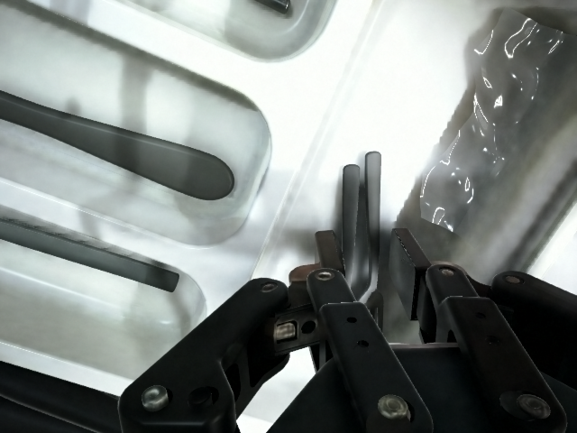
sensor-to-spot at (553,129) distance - 14 cm.
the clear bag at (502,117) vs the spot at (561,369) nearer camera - The spot at (561,369).
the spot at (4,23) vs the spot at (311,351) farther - The spot at (4,23).
